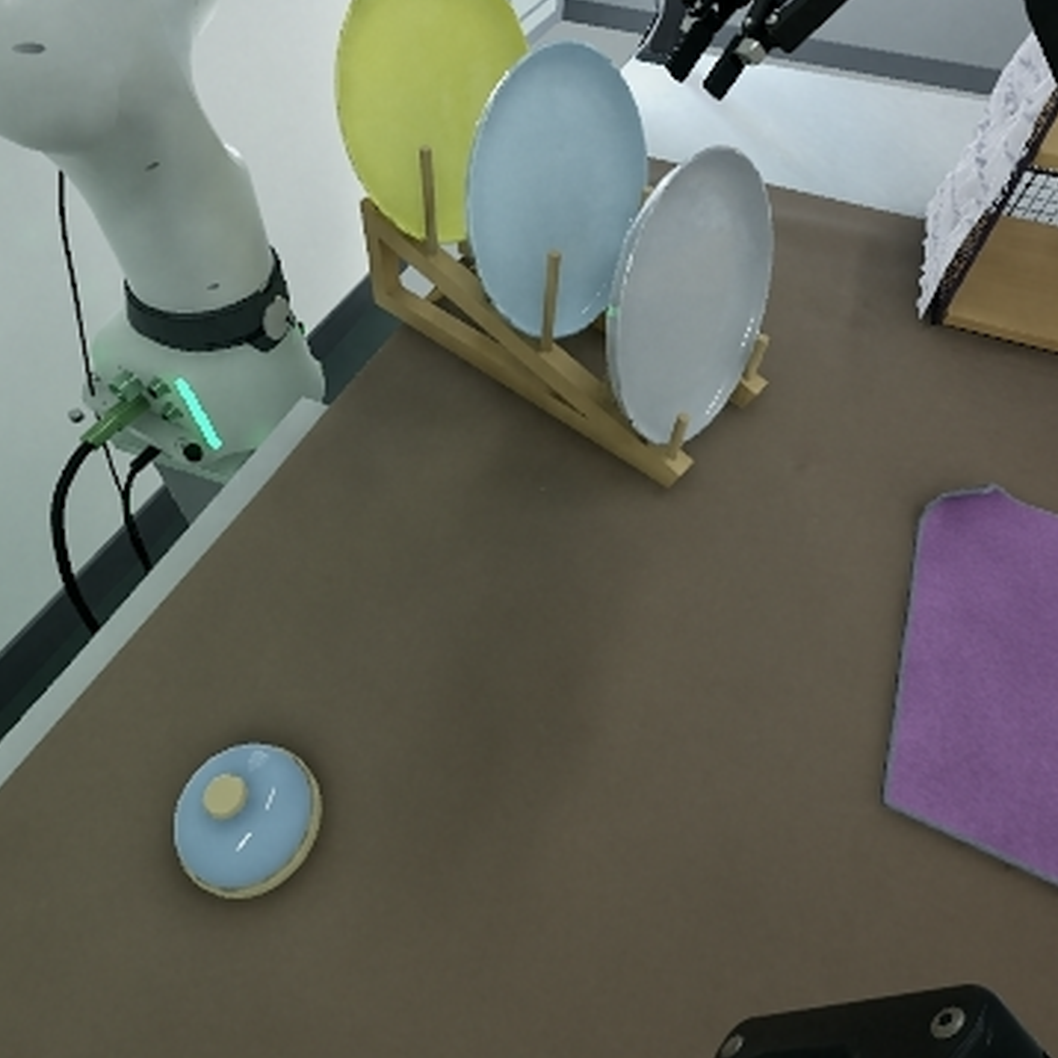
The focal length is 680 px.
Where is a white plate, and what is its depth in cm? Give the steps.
Pixel: (701, 264)
Endpoints: (652, 442), (726, 145)
Apparent size = sqrt((726 - 652)^2 + (442 - 145)^2) = 306 px
Real size ≈ 18.6 cm
Depth = focal length * real size / apparent size = 680 * 18.6 / 306 = 41.3 cm
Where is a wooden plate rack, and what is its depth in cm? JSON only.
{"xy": [557, 388], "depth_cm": 49.2}
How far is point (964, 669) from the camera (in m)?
0.390
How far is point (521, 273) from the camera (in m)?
0.471
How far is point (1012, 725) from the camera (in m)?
0.369
